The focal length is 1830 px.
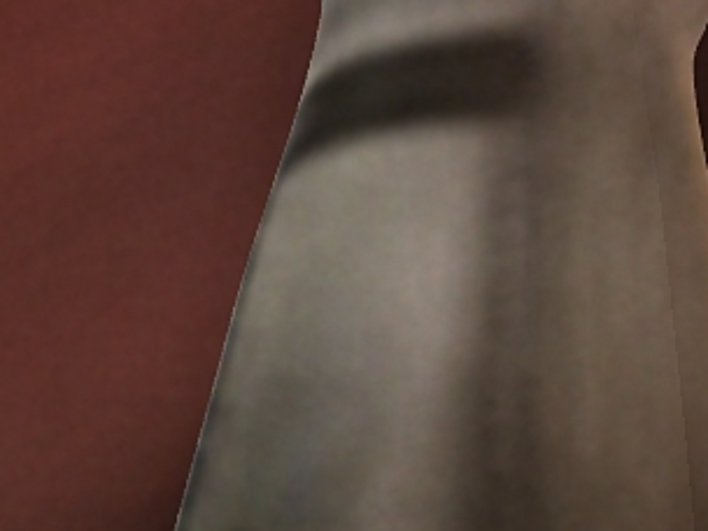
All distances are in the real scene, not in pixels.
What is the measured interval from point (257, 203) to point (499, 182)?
0.051 metres

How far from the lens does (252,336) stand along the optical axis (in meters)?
0.076

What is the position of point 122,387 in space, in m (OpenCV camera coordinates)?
(-0.014, 0.008, 0.116)

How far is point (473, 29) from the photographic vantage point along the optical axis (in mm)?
83

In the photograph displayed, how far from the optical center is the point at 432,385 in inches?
2.69

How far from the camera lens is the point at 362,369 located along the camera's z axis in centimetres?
7.0

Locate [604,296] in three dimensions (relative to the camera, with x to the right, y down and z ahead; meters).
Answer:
(0.010, 0.001, 0.070)

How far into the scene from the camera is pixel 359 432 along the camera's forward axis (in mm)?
68

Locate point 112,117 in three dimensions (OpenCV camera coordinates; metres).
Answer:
(-0.017, -0.010, 0.130)

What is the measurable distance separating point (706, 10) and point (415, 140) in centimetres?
2.7

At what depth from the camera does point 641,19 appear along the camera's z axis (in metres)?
0.085

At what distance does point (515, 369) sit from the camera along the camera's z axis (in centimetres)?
6.8

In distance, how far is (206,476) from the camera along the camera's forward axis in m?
0.072

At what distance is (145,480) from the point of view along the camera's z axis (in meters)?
0.112
